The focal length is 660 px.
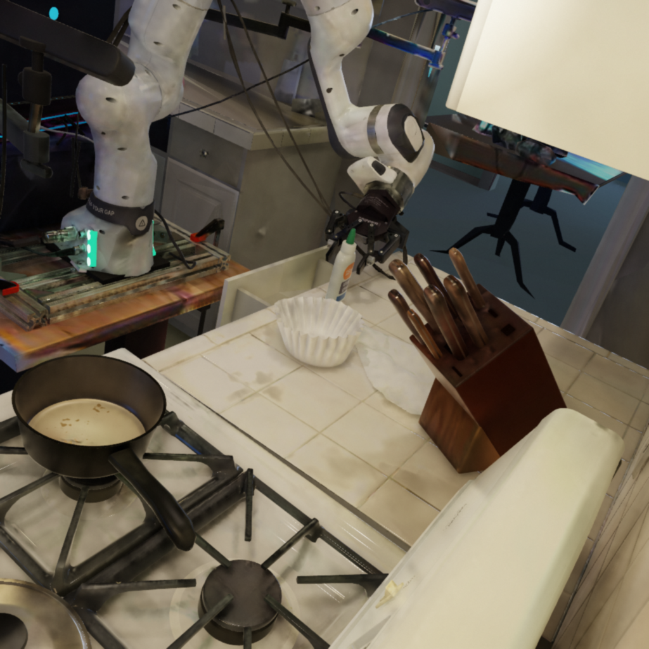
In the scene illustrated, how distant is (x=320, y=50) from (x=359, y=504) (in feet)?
2.592

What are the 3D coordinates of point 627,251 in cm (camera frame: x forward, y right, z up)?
(214.9, 98.6, 23.8)

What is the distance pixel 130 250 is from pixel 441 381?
0.696m

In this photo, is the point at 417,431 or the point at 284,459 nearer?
the point at 284,459

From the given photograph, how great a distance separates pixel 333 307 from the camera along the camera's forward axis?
1131 mm

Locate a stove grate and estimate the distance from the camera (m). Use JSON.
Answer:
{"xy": [220, 504], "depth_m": 0.743}

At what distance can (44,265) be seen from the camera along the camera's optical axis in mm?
1330

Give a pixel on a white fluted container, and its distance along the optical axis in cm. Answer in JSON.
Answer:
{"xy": [305, 329], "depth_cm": 110.5}

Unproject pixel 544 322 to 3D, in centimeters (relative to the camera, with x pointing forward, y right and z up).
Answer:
(138.0, 46.0, 0.5)

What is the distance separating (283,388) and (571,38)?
0.597m

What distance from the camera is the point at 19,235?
141.5 cm

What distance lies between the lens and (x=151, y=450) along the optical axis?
2.710ft

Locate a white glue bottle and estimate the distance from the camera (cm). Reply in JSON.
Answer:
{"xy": [337, 288], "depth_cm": 119.8}

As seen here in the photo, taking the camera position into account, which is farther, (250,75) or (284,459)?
(250,75)

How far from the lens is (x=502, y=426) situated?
0.857 metres

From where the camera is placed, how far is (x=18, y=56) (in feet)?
4.272

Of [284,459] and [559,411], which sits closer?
[559,411]

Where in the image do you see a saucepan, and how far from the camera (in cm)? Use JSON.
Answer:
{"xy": [120, 408], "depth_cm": 79.5}

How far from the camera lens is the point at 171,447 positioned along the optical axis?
32.43 inches

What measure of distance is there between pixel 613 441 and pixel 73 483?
1.785 feet

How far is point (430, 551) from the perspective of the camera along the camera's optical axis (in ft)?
1.622
